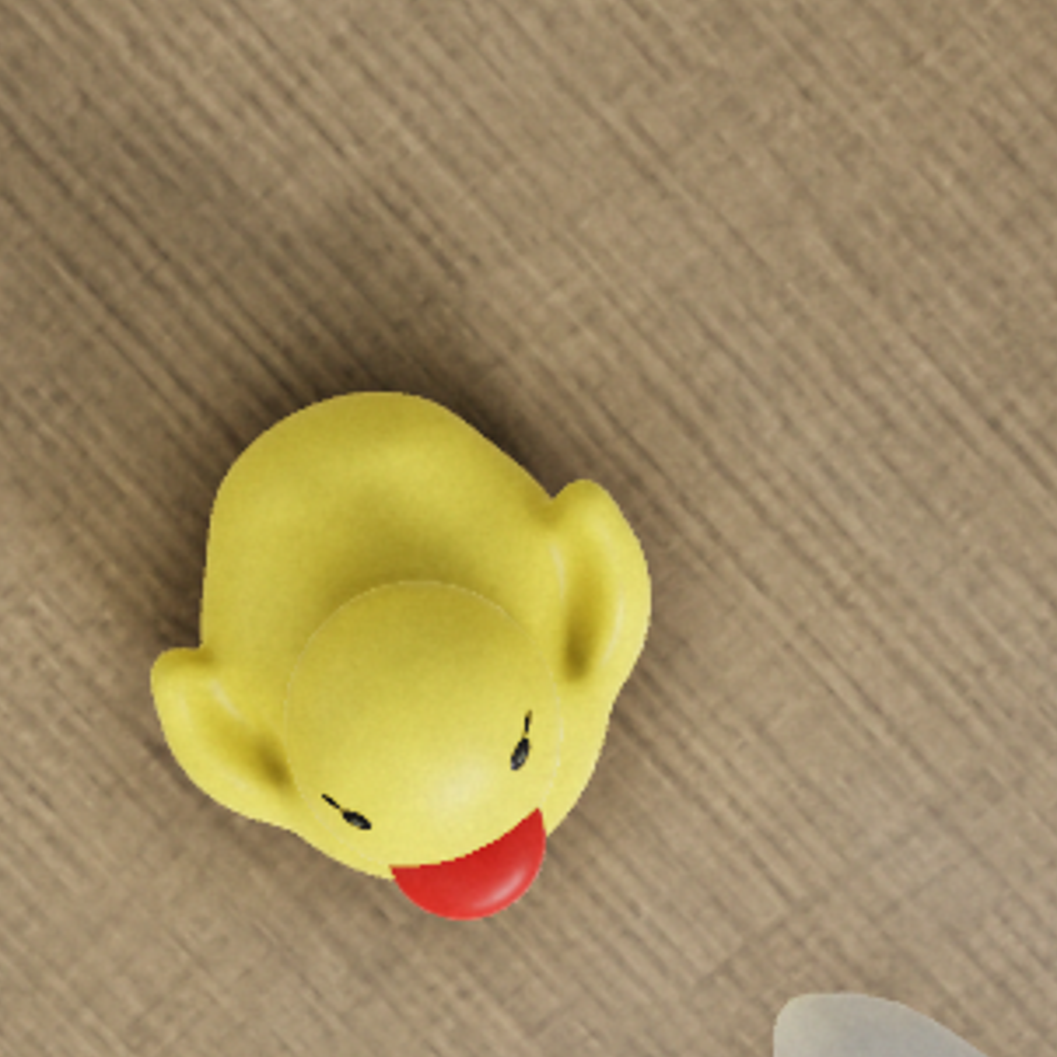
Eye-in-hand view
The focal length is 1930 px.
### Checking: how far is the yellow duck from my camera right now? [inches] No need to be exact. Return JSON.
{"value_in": 4}

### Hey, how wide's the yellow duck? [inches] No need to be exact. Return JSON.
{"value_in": 1}

